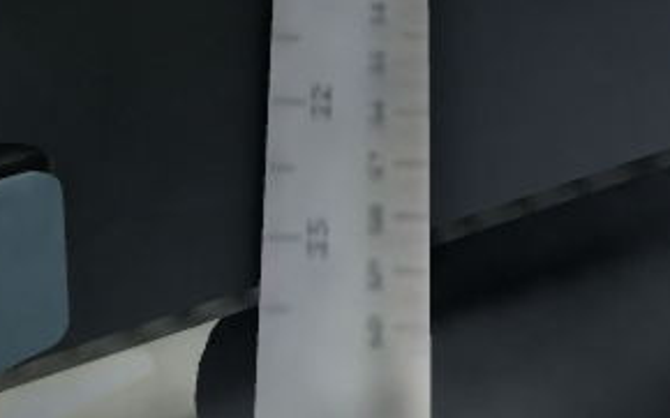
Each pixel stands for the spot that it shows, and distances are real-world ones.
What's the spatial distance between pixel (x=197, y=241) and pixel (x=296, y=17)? My estimate is 4.6 centimeters.
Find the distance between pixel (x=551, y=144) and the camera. It's roughly 18.0 centimeters from the lens.
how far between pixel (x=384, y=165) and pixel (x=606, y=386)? roughly 45.3 centimeters
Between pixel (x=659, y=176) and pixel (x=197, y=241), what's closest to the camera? The closer one is pixel (x=197, y=241).
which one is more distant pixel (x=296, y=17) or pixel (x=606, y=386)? Probably pixel (x=606, y=386).
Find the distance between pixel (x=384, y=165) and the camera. It's 17.4 centimeters away.
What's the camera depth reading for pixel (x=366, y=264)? Close to 16.9 centimeters.
